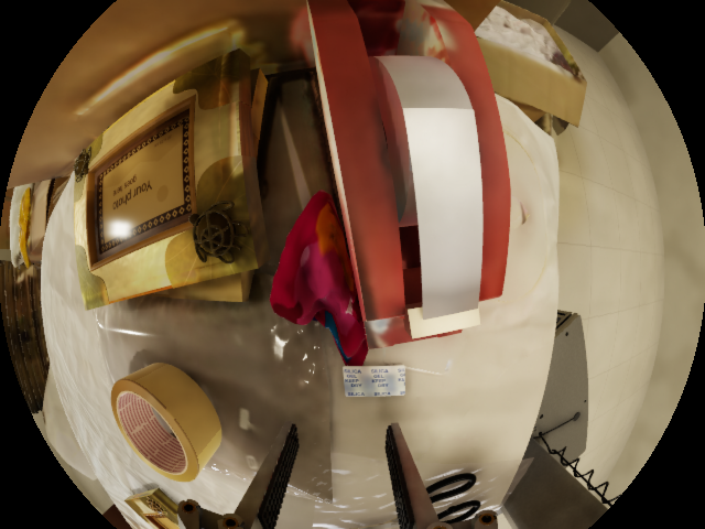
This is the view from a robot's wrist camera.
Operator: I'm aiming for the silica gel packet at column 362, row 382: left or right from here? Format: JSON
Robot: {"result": "right"}
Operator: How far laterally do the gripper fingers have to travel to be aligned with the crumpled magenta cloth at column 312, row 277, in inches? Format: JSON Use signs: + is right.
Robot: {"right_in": -0.6}
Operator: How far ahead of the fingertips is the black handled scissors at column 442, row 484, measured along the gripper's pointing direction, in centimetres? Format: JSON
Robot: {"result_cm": 2.7}
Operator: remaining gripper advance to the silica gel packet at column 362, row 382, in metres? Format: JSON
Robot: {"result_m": 0.035}
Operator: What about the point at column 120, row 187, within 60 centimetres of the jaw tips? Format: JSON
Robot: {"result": true}
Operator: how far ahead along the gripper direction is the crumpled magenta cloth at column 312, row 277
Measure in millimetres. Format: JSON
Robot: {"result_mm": 10}
